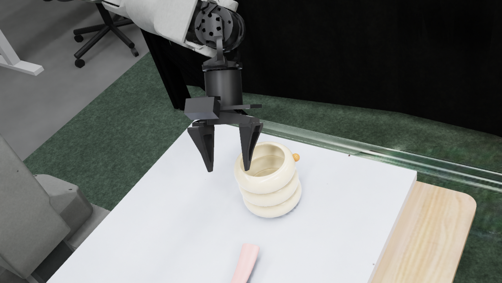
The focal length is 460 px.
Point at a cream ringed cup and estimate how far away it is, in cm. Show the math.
Pixel: (273, 182)
Edge pixels: (265, 141), (269, 217)
Size in the image = √((269 - 265)² + (217 - 141)²) = 76 px
Real size ≈ 12.9 cm
Distance = focal length · real size / size in the image = 460 · 12.9 / 76 = 78.1 cm
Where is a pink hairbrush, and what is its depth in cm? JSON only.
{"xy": [252, 252], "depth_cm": 72.0}
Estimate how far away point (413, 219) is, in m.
0.752
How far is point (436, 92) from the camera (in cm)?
166.7
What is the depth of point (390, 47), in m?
1.662
